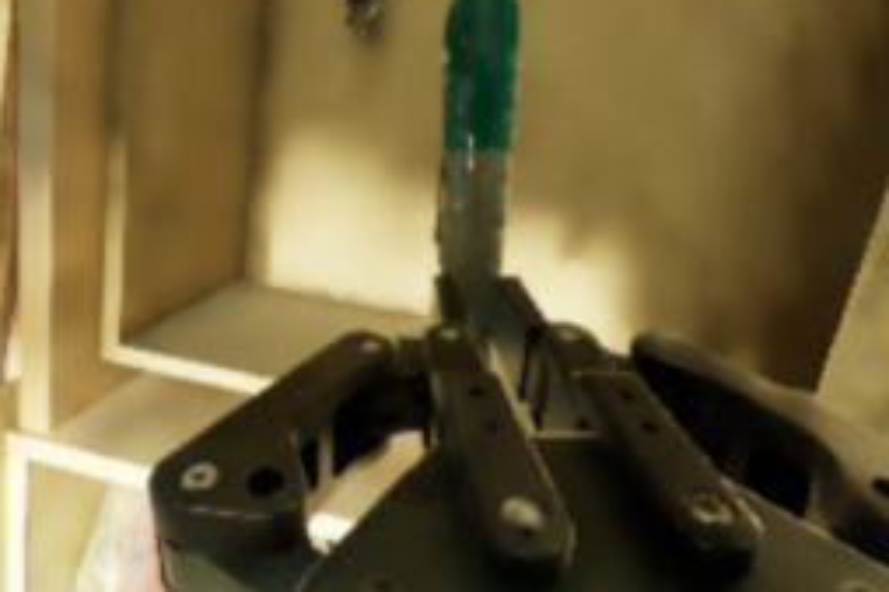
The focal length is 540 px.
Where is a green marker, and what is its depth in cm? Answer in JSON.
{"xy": [470, 124], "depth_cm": 15.1}
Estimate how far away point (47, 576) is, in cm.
34.3
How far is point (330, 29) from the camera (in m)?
0.377
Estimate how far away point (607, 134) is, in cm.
35.8
